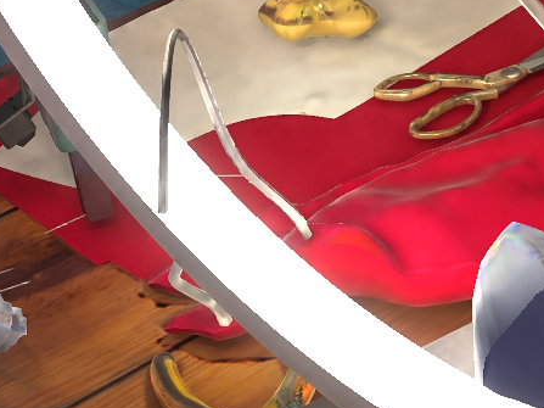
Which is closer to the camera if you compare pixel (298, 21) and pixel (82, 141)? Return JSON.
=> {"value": "pixel (82, 141)"}
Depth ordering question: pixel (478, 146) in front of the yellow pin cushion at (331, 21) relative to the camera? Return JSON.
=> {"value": true}
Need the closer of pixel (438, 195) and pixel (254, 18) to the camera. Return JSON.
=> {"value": "pixel (438, 195)"}
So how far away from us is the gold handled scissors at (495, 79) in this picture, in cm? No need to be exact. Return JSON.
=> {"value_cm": 104}
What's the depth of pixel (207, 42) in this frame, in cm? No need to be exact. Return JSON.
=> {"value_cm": 116}
